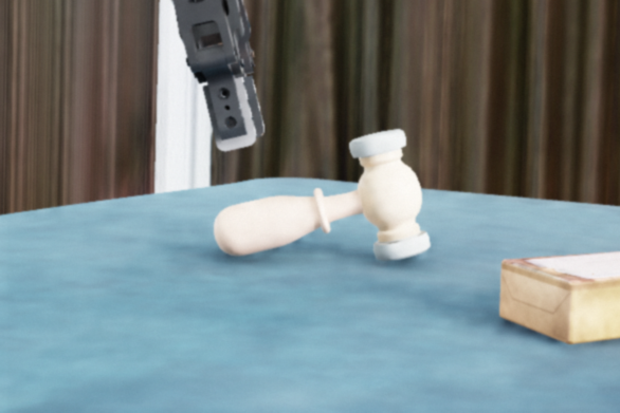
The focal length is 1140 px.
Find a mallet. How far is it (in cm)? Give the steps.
Pixel: (253, 221)
Endpoints: (215, 239), (420, 188)
Size in pixels = √((420 - 215)² + (239 - 188)²) = 211 px
Actual size ≈ 12.0 cm
Distance = focal length × actual size / size in pixels = 1140 × 12.0 / 211 = 64.8 cm
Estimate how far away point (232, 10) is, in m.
0.62
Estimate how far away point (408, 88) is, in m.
1.10
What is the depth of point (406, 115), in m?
1.10
